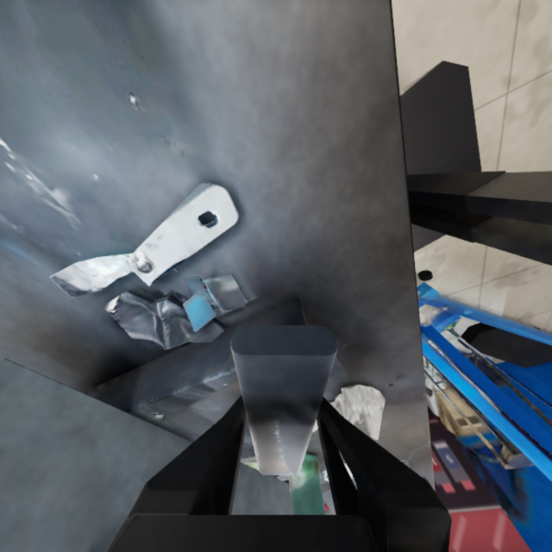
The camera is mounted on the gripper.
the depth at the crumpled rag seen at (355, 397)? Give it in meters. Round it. 0.23 meters
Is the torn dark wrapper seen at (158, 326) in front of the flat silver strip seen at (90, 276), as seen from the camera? no
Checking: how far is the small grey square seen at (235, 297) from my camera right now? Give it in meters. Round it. 0.16 meters
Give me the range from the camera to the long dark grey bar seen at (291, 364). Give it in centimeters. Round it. 8 centimeters
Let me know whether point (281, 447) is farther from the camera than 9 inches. no
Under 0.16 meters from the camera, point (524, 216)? no
